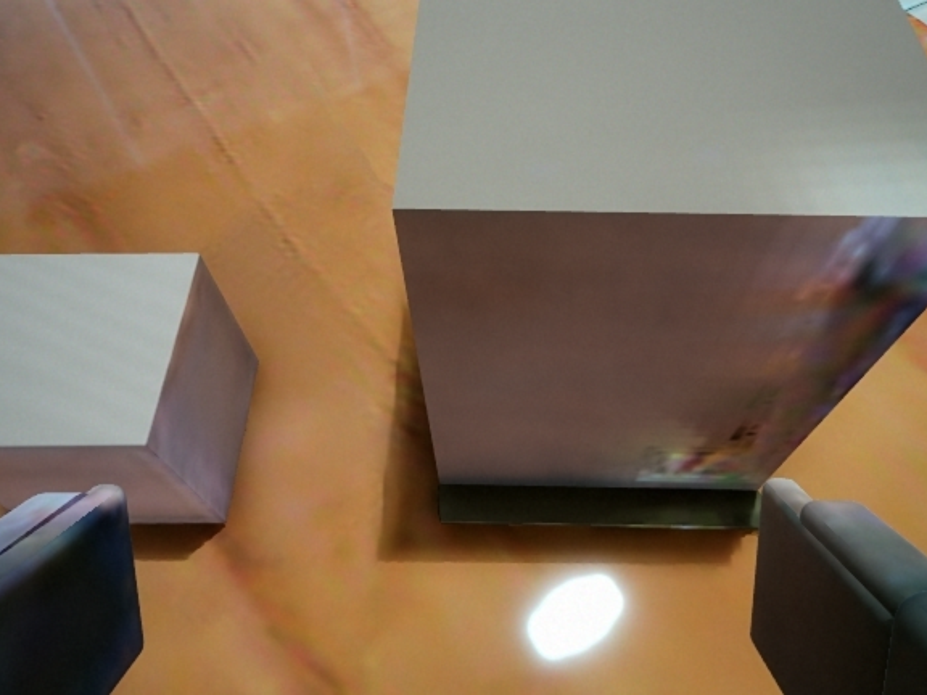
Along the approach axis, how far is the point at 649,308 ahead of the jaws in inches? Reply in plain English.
1.6 in more.
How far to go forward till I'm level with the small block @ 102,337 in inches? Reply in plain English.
That'd be 3.3 in.
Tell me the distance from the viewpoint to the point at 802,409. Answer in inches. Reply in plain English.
It's 6.6 in away.
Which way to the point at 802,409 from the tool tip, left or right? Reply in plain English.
I'm going with right.
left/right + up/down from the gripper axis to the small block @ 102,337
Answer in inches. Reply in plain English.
Go 3.7 in to the left and 0.5 in up.
